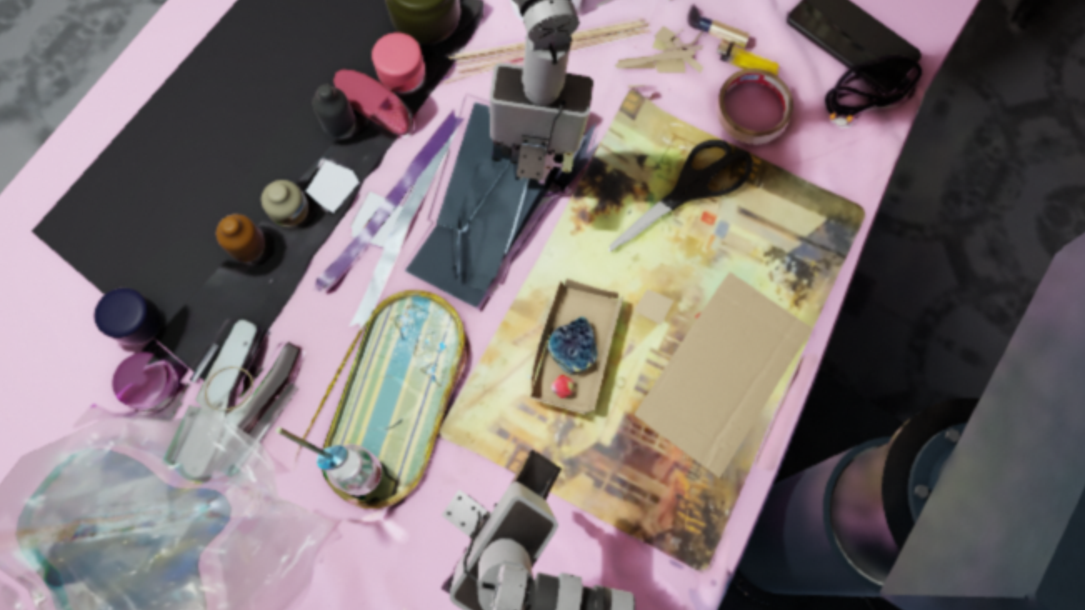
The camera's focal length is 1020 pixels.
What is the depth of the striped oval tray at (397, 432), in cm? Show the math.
Actual size: about 24.7 cm
Edges: (356, 506), (433, 293)
Apparent size = sqrt((433 - 356)^2 + (506 - 293)^2) = 226 px
Depth = focal length * actual size / apparent size = 1020 * 24.7 / 226 = 111.5 cm
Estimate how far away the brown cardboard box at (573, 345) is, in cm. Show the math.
Actual size: about 14.2 cm
Edges: (558, 406), (589, 285)
Apparent size = sqrt((589 - 558)^2 + (406 - 285)^2) = 125 px
Depth = focal length * actual size / apparent size = 1020 * 14.2 / 125 = 115.9 cm
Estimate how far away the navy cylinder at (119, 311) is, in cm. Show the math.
Actual size: about 6.9 cm
Edges: (98, 301), (158, 331)
Apparent size = sqrt((158 - 98)^2 + (331 - 301)^2) = 67 px
Depth = focal length * actual size / apparent size = 1020 * 6.9 / 67 = 105.0 cm
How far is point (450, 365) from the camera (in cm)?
114.6
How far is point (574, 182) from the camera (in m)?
1.232
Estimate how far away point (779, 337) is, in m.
1.180
